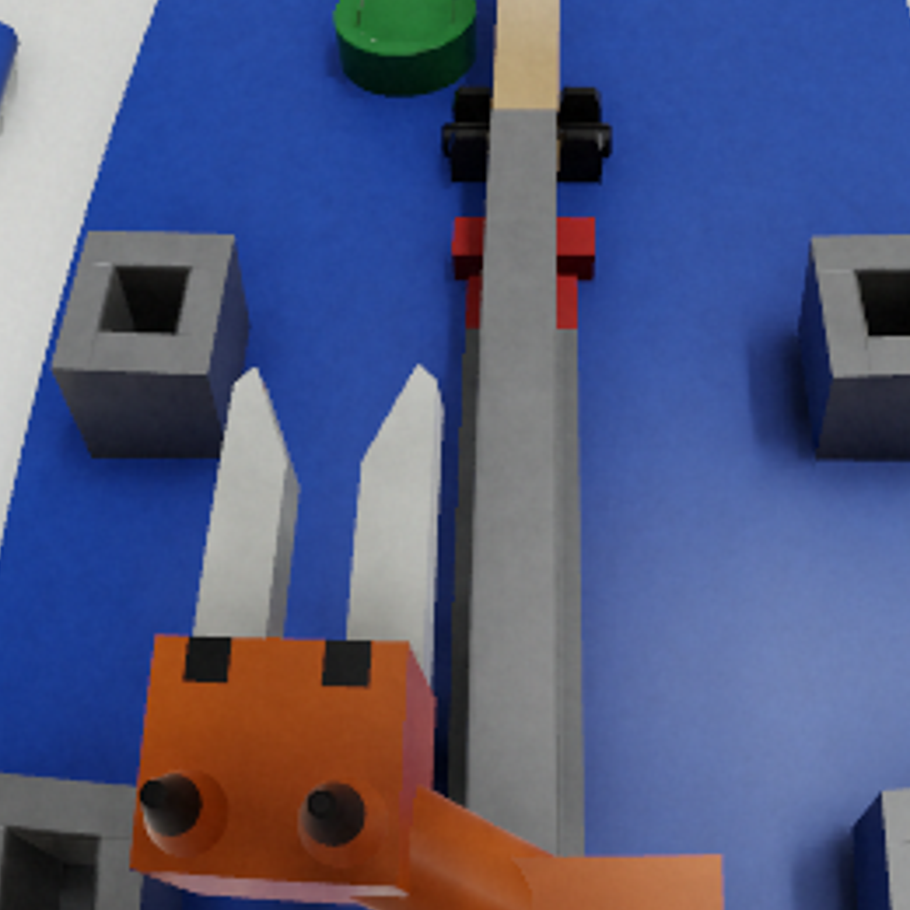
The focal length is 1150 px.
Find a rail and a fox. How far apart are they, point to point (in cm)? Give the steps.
Rail: pixel (519, 295), depth ≈ 18.2 cm
Fox: pixel (232, 789), depth ≈ 8.7 cm
Offset across the image ≈ 5.7 cm
Depth offset = 18.2 − 8.7 = 9.5 cm
Total distance = √(offset across the image² + depth offset²) = √(5.7² + 9.5²) = 11.1 cm
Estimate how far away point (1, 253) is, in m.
0.230
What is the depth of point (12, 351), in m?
0.218
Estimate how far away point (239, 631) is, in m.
0.102
